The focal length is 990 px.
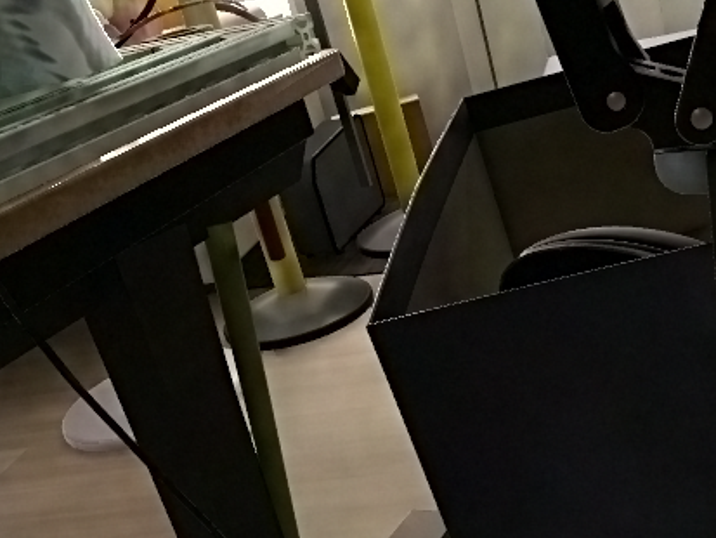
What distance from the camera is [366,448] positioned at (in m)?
1.70

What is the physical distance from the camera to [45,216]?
701mm

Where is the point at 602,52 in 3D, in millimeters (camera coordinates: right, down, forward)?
(52, -46, 206)

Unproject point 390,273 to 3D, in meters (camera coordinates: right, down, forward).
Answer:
(0.013, 0.002, 0.367)

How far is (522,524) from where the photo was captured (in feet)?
1.13

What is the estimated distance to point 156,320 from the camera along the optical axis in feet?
2.73

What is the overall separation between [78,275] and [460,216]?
0.35m

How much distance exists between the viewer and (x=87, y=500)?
1828 millimetres

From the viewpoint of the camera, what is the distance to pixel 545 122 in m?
0.59

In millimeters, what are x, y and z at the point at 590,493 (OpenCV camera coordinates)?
(81, 79, 335)

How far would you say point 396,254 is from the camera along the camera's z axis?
381 mm

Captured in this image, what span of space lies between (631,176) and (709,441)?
0.31m

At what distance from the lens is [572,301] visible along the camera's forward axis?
308mm

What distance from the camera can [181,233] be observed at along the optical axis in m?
0.86

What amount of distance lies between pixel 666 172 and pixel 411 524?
1.05 m
